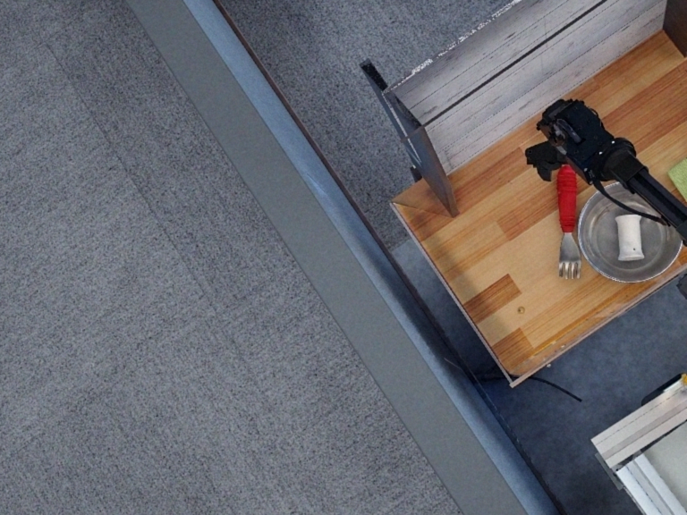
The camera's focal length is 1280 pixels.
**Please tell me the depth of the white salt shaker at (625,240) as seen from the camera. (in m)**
1.50 meters

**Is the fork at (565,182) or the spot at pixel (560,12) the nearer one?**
the spot at pixel (560,12)

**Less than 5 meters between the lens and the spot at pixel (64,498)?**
yes

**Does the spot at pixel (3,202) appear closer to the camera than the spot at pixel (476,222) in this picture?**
no

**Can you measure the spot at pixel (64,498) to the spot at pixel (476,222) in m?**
1.01 meters

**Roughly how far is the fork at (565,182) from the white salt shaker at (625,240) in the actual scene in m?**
0.10 meters

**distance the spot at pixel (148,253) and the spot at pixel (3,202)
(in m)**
0.29 meters

